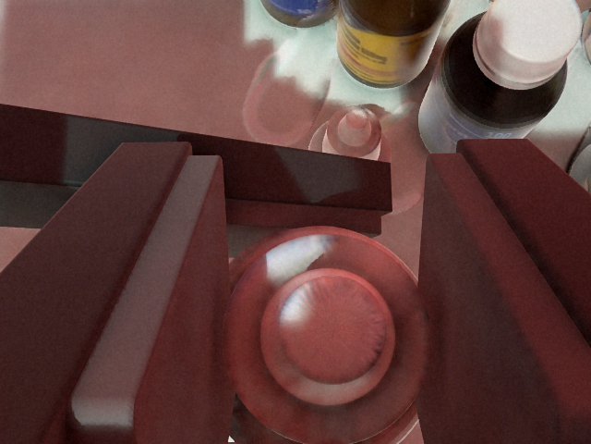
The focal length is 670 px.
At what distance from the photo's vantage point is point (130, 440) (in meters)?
0.030

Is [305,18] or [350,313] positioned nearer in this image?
[350,313]

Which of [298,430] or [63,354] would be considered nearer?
[63,354]

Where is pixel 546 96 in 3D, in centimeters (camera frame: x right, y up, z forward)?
(8.0, 4.0, 21.5)

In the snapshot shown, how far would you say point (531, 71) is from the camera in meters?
0.197

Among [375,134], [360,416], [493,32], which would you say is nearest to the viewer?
[360,416]

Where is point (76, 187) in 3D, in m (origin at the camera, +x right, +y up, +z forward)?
(-0.024, 0.004, 0.074)

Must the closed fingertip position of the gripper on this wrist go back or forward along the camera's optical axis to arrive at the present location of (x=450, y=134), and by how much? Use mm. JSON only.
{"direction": "forward", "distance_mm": 178}

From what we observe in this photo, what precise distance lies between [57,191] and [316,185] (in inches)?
1.21

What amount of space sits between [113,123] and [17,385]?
0.166 feet

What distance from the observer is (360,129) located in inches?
8.04

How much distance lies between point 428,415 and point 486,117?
173 mm

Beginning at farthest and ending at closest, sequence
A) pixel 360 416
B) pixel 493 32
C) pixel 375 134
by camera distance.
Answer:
pixel 375 134 > pixel 493 32 > pixel 360 416

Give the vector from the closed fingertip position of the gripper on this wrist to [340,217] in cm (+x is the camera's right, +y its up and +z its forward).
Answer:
(0.3, 0.6, 1.8)

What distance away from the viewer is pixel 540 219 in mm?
45

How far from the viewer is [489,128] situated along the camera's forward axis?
0.224 m

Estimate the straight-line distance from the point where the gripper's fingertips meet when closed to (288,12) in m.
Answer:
0.228

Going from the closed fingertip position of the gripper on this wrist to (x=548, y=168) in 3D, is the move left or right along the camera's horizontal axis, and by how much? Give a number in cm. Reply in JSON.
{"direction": "right", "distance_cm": 1.8}

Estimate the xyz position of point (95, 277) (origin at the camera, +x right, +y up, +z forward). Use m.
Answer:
(-0.012, -0.003, 0.039)

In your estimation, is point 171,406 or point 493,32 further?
point 493,32

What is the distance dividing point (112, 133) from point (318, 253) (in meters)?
0.032

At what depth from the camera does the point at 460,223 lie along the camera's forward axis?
48mm

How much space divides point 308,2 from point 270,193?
8.00 inches

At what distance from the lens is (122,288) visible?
0.129 feet

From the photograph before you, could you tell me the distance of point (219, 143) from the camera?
0.081 m

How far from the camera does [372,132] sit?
0.214 m
